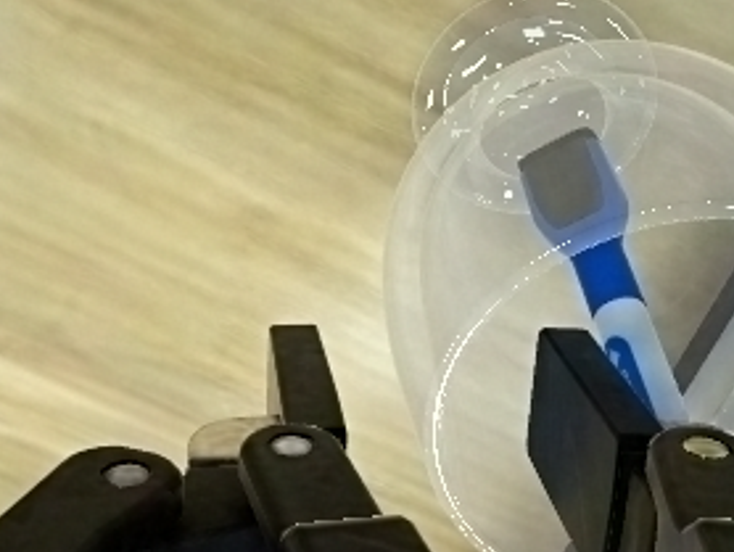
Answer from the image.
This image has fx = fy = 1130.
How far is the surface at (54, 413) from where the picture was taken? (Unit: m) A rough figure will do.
The surface at (54, 413) sits about 0.34 m away.
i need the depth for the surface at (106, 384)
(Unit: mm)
About 339 mm from the camera.
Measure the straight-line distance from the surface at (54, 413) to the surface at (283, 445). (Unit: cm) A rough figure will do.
Just about 24 cm.
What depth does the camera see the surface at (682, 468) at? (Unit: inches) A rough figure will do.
5 in.
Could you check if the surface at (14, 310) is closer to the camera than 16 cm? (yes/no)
no
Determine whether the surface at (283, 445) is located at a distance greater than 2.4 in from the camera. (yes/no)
yes
